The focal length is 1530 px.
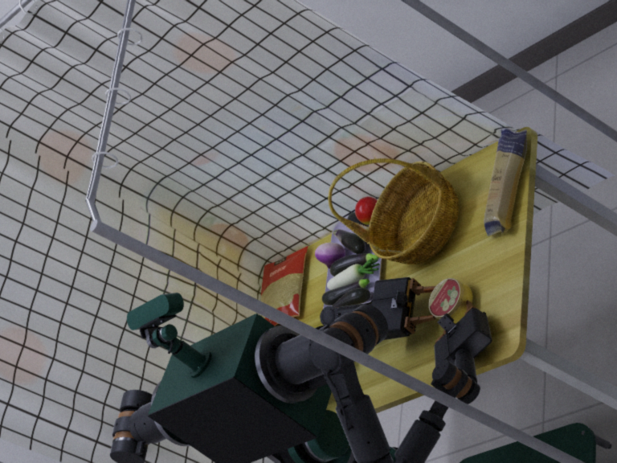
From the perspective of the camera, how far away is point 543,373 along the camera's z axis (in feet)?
14.146

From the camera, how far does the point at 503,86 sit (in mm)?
5056

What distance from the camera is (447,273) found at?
3.591 metres

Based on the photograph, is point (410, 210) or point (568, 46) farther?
point (568, 46)

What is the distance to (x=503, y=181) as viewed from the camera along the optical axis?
3495mm

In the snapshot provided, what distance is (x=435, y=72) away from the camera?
5060mm

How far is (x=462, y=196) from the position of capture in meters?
3.674

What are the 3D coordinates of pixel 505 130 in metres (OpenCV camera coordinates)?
(0.462, -0.236, 3.584)

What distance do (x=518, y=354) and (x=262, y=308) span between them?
781 mm

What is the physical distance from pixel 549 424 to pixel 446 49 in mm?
1361

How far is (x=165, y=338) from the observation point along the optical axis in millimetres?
3238

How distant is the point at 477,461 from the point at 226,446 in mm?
881

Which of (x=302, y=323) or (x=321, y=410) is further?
(x=321, y=410)

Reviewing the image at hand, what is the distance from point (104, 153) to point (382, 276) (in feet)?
4.136

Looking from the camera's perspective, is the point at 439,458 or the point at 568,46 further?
the point at 568,46

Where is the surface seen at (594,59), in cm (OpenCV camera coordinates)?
(88.2, -53.0, 473.4)

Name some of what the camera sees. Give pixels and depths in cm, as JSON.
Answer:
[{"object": "wicker basket", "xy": [400, 216], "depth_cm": 381.0}, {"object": "red pasta bag", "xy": [279, 297], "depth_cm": 406.2}, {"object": "purple onion", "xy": [325, 255], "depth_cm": 391.7}, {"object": "white radish", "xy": [355, 276], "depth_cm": 382.6}, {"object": "long food package", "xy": [510, 177], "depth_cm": 349.9}, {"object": "tin lid", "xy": [440, 301], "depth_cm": 348.2}]

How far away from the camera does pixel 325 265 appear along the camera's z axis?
13.203 ft
